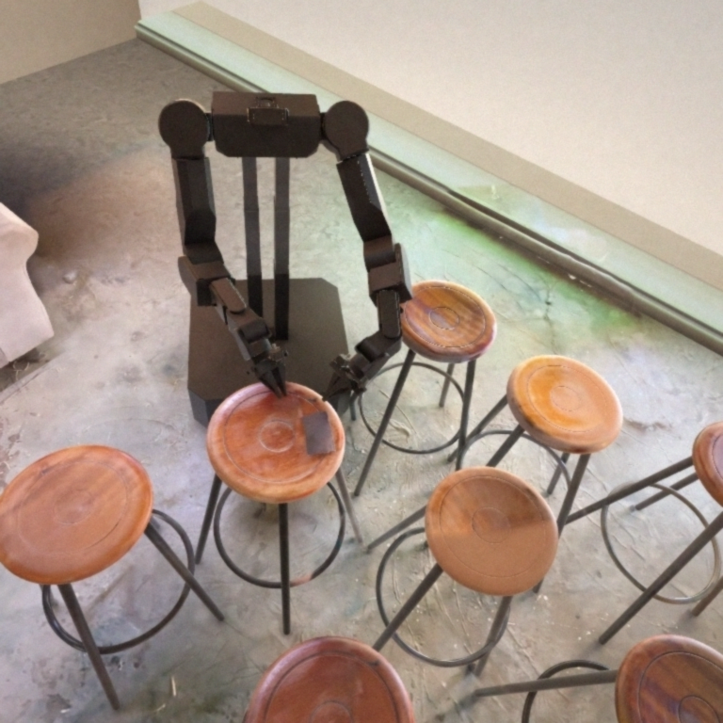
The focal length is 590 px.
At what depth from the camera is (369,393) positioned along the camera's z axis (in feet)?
8.151

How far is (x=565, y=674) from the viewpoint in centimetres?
188.2

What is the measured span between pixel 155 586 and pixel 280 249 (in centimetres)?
117.4

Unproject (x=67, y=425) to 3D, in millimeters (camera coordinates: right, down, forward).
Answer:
(-1123, 243, 2237)

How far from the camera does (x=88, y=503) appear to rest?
1271 mm

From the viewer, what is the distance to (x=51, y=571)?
3.820 feet

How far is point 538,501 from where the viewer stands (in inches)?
54.48

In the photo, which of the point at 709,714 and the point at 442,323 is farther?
the point at 442,323

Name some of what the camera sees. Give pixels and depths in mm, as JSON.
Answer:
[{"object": "orange wooden stool", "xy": [242, 435], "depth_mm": 1417}, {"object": "dark rectangular sheet", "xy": [320, 444], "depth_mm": 1424}]

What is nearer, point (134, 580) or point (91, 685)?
point (91, 685)

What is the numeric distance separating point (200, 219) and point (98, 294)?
1.356 meters

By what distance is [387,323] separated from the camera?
148.9cm

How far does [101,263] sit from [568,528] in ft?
7.749

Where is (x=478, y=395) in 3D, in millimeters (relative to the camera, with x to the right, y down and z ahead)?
(508, 149, 2539)

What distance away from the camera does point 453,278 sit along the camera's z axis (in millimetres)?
2986

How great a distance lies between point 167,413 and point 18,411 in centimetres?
55.3

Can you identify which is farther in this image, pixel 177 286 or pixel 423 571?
pixel 177 286

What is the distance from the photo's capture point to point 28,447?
216.2 centimetres
